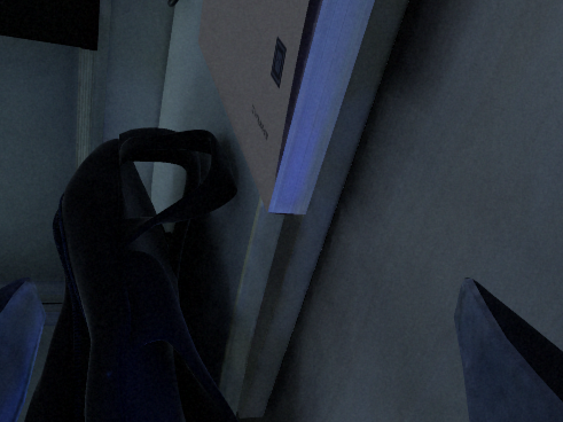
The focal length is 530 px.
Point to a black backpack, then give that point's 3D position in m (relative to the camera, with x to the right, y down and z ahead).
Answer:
(135, 395), at (-0.071, 0.090, 0.259)

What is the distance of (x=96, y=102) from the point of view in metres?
0.693

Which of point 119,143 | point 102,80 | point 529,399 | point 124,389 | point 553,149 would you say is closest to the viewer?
point 529,399

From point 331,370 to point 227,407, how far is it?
6.8cm

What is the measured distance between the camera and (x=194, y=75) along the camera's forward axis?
48.5 centimetres

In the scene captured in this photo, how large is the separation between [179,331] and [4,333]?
197 millimetres

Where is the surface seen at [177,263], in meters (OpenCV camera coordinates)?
(-0.089, 0.045, 0.454)

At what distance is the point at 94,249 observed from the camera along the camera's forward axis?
0.934ft

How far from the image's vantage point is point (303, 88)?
0.191 metres

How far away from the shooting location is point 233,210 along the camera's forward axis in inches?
13.20

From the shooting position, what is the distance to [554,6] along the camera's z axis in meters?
0.179

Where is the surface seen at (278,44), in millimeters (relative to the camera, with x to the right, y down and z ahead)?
(-1, -65, 205)

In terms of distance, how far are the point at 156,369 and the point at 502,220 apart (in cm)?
19.4

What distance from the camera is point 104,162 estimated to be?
0.360 meters

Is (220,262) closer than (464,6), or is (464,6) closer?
(464,6)

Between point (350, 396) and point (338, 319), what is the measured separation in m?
0.044

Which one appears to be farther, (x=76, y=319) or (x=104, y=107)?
(x=104, y=107)

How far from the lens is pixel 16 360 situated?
0.091 m

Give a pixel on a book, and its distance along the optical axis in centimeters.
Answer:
(256, 43), 23.6 centimeters
